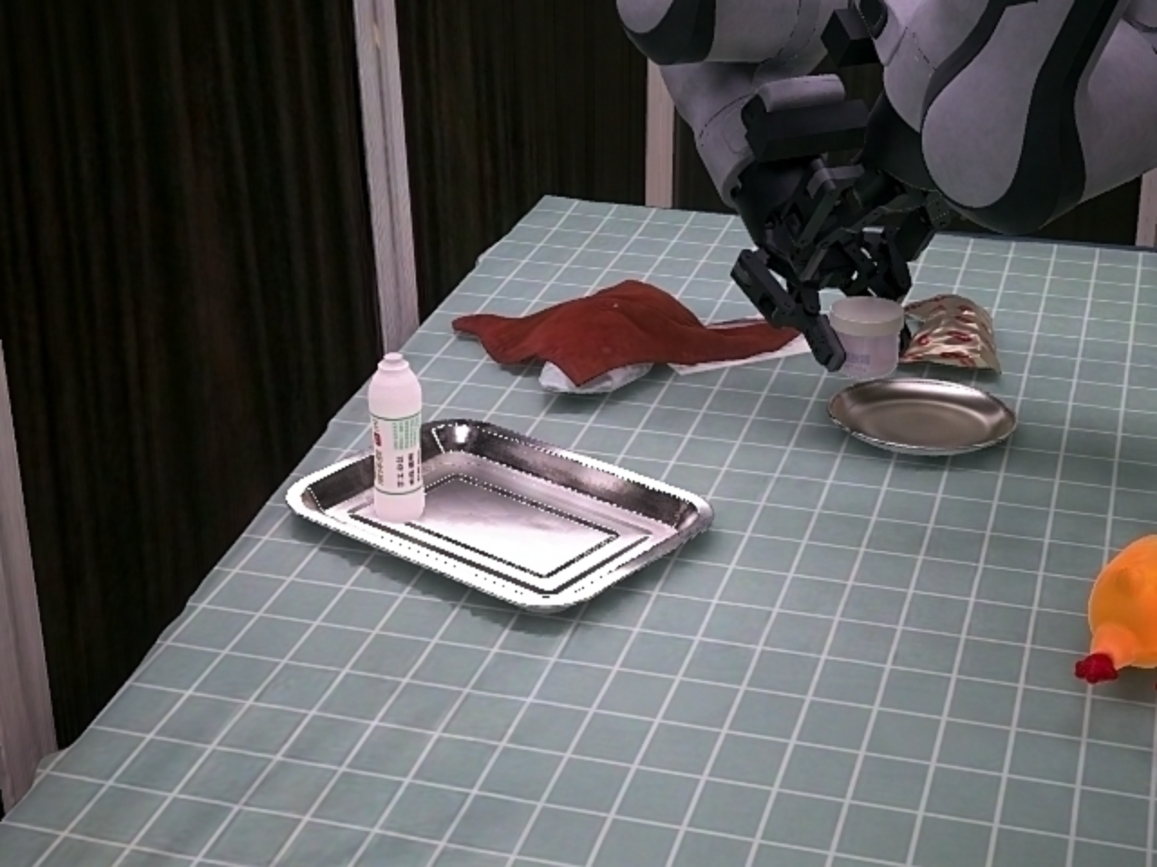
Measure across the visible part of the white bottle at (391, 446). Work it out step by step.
Actual size ≈ 2.9 cm
Opposite edges: (374, 447), (419, 445)
Apparent size = √((419 - 374)² + (447 - 445)²) = 45 px
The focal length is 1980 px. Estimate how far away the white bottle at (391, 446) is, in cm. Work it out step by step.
Depth = focal length · actual size / apparent size = 1980 · 2.9 / 45 = 127.6 cm
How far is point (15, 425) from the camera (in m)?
1.850
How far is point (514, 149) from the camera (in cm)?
213.2
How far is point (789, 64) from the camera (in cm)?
148.6
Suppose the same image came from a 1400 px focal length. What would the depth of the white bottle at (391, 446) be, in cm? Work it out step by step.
Depth = focal length · actual size / apparent size = 1400 · 2.9 / 45 = 90.2 cm
